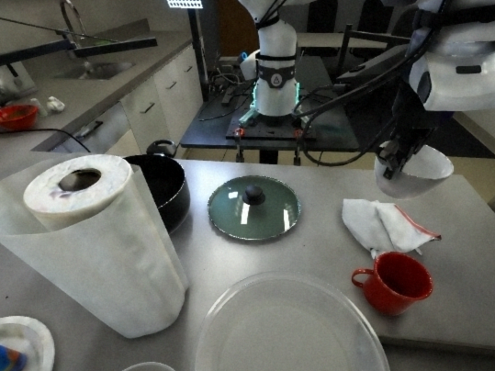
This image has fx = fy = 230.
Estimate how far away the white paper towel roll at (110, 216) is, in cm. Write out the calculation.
Physical span ≈ 15.6 cm
Opposite edges: (57, 286), (143, 175)
Apparent span = sqrt((143 - 57)^2 + (286 - 175)^2) = 140 px
Distance from the camera = focal length * physical span / apparent span = 230 * 15.6 / 140 = 25.6 cm
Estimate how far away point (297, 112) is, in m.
0.849
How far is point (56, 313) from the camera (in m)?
0.432
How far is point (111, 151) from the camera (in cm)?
128.7
